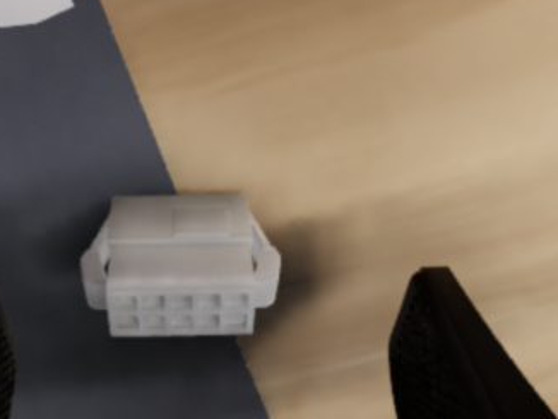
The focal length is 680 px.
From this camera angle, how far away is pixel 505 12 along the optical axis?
0.11 meters

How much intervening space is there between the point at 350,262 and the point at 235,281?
38mm

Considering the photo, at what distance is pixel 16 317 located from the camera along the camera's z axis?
13.3cm

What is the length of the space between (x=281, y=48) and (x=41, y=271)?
63 mm

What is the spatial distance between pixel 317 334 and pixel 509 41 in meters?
0.07

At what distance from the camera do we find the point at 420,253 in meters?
0.14

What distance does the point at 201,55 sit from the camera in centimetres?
10.5

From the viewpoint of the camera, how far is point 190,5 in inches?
3.93

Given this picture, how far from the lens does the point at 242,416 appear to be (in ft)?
0.52

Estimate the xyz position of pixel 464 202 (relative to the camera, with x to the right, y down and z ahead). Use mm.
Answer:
(36, -1, 129)

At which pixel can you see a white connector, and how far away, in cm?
(209, 291), 10.0 cm

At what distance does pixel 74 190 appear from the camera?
11.6 cm

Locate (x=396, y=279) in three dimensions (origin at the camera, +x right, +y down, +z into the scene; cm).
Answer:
(2.4, 1.4, 13.8)

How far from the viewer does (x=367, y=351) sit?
15.0 cm
